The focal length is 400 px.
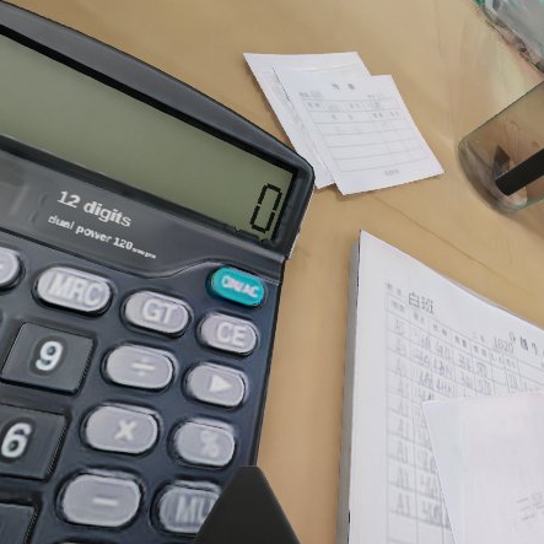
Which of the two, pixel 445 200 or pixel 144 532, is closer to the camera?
pixel 144 532

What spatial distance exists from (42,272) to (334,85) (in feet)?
0.652

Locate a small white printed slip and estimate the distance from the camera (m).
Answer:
(361,122), 0.232 m

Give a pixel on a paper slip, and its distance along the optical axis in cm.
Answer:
(273, 89), 19.9 cm

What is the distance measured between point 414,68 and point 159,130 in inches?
10.40

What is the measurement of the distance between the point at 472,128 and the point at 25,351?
33.7 centimetres

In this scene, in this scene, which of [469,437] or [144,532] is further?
[469,437]

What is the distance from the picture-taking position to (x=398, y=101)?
0.860 feet

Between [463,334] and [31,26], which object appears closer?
[31,26]

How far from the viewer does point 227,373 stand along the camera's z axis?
0.374ft

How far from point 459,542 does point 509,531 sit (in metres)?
0.030

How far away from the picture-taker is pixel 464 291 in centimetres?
21.4

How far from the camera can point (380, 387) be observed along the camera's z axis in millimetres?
160

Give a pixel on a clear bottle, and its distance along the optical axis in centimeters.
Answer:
(509,168), 25.6 centimeters

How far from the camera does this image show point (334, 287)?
17.8 centimetres

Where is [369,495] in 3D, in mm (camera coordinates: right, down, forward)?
(31, 72, 142)

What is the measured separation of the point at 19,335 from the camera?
0.295 feet

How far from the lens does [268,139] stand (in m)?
0.127

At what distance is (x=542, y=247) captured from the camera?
29.9 cm

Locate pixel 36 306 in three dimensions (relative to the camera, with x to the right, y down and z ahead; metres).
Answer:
(-0.057, 0.008, 0.096)
